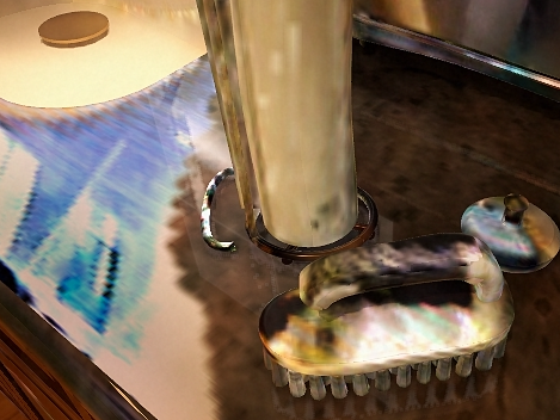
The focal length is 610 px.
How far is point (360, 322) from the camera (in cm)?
27.6
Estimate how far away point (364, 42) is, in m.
0.519
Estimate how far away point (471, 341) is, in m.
0.268
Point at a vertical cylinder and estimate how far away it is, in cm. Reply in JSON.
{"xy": [223, 78], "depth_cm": 27.3}
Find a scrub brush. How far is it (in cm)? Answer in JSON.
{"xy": [336, 310], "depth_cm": 28.1}
